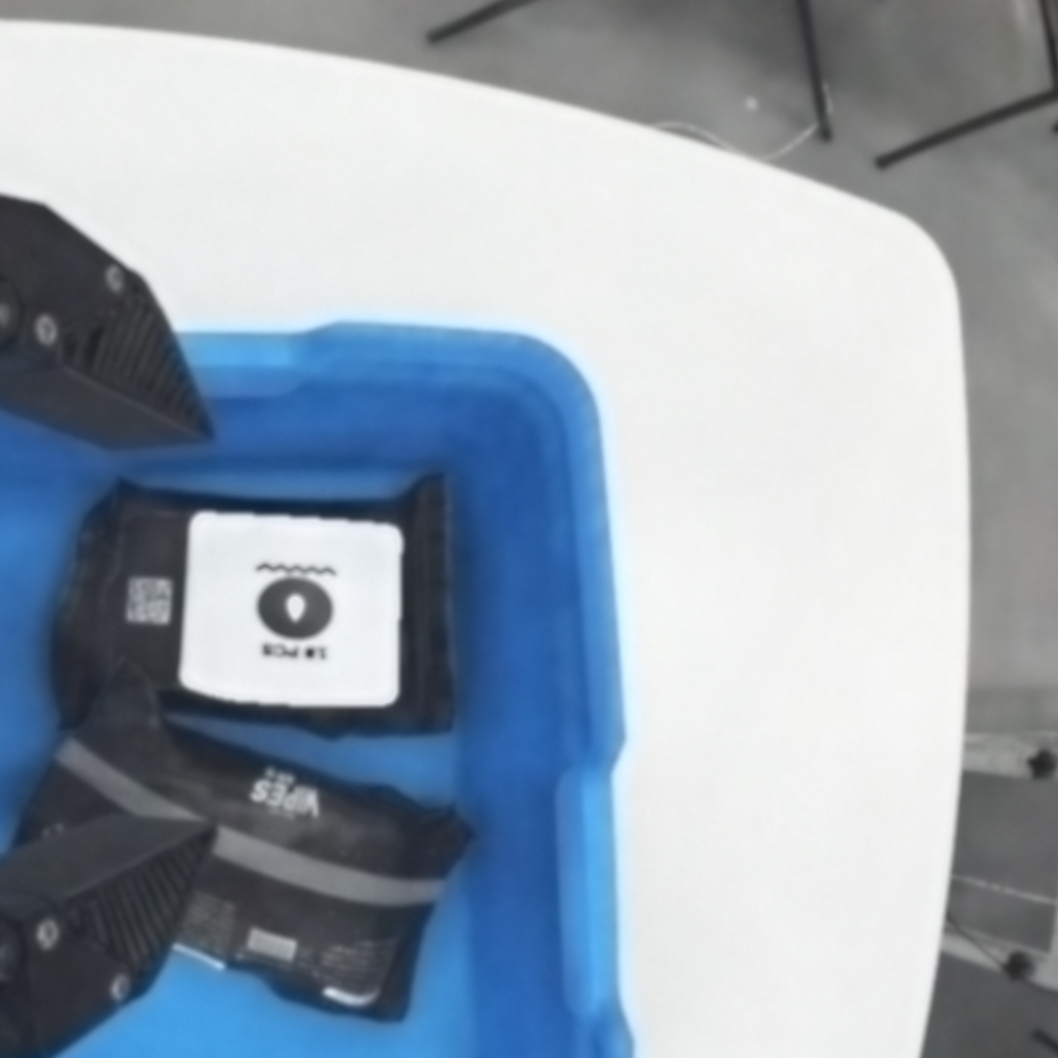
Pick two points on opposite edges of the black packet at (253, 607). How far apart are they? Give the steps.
True size: about 12.5 cm
Opposite edges: (56, 610), (448, 606)
Size in pixels = sqrt((448 - 56)^2 + (610 - 606)^2) = 392 px
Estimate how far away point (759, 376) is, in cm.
35.8
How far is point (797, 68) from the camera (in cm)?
136.4
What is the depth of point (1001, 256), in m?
1.466
